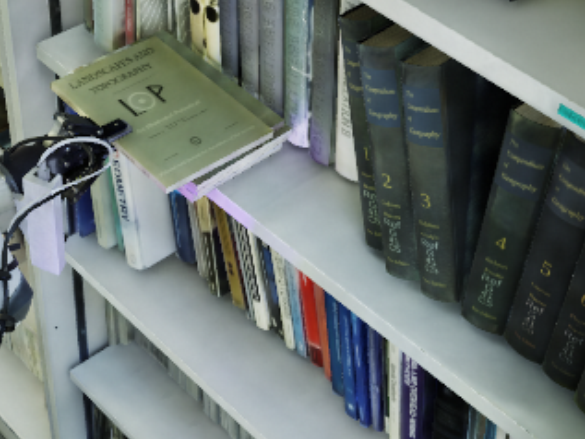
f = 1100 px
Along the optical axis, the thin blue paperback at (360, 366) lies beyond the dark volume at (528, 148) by 0.47m.
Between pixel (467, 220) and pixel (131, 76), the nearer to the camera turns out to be pixel (467, 220).
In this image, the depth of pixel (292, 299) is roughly 1.60m.
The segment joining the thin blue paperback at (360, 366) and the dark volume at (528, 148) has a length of 0.56m.
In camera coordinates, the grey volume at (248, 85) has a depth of 1.43m.
